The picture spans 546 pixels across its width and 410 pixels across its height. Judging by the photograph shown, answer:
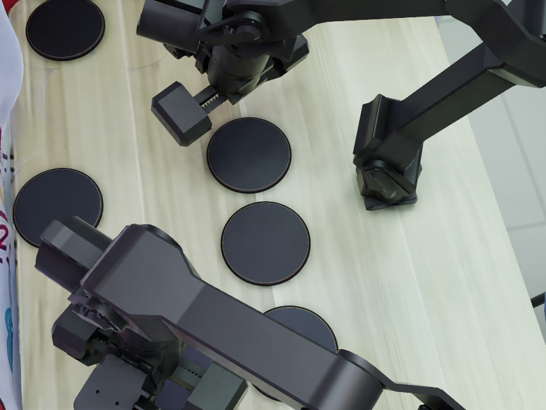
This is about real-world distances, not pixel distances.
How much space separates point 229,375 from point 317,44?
529mm

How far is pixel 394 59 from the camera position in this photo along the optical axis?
1027 mm

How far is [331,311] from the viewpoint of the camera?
2.885 ft

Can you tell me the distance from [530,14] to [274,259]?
421 millimetres

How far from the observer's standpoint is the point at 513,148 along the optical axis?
5.944 feet

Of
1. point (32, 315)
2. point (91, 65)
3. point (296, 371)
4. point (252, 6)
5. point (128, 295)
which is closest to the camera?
point (296, 371)

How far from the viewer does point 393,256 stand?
909 mm

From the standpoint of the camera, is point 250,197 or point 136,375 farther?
point 250,197

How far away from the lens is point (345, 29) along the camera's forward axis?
104.6 centimetres

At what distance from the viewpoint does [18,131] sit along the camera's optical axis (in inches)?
38.31

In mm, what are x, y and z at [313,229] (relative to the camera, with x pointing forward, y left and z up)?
(922, -51, -31)

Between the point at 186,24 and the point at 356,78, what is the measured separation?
374 mm

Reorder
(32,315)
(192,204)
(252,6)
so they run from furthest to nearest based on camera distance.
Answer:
(192,204), (32,315), (252,6)

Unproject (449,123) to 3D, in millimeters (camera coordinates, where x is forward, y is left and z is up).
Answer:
(750, -177, 82)

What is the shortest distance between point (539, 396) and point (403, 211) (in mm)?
265

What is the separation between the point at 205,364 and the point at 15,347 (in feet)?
0.76

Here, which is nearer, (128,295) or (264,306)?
(128,295)

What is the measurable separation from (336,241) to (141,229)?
0.41 m

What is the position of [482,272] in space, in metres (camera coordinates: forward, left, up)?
(0.902, -0.255, -0.082)

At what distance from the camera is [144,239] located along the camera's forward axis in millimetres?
540

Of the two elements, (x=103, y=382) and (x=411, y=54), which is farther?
(x=411, y=54)

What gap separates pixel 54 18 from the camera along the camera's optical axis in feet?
3.41

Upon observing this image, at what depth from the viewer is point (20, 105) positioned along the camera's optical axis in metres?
0.99
